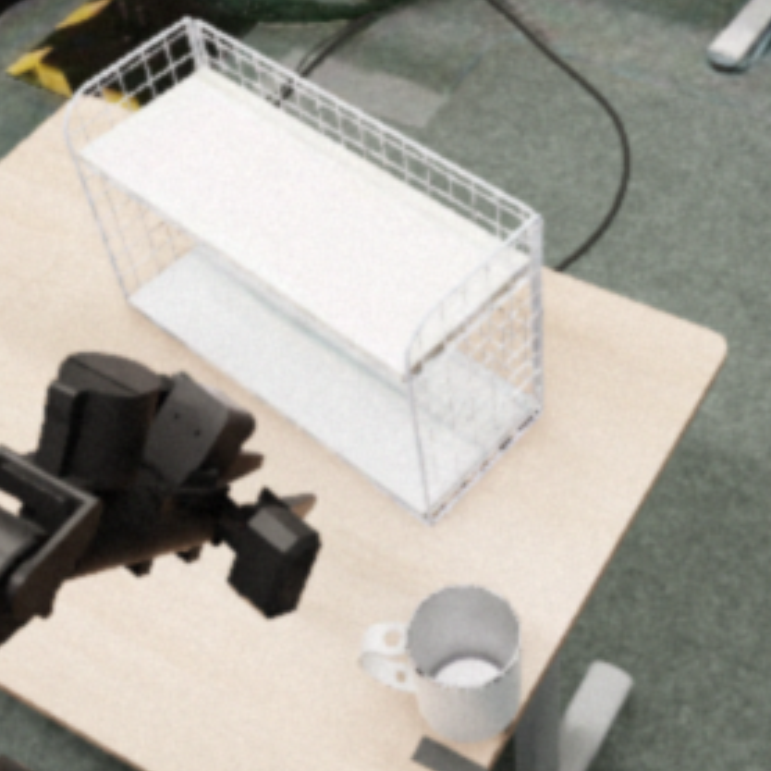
Q1. How much distance separates the camera from the wire rack (centimetres)?
A1. 106.1 centimeters

Q2. Where along the depth axis is the white mug, counting from the camera (centimetres)?
A2. 106.9 centimeters

Q3. width of the white mug (centimetres)?
A3. 10.6 centimeters

